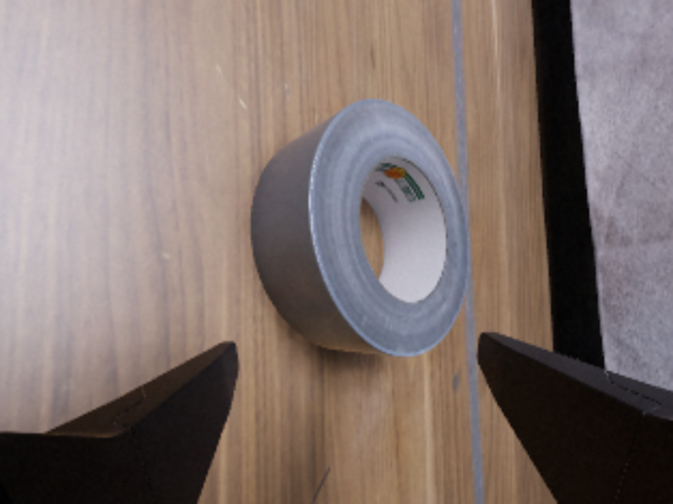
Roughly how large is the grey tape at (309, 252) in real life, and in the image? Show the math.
Actual size ≈ 12.3 cm
Edge pixels: (360, 100), (360, 351)
Size in pixels = 351 − 100 = 251 px
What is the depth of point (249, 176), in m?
0.18
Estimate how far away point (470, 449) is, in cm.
31.9
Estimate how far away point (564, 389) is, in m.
0.07
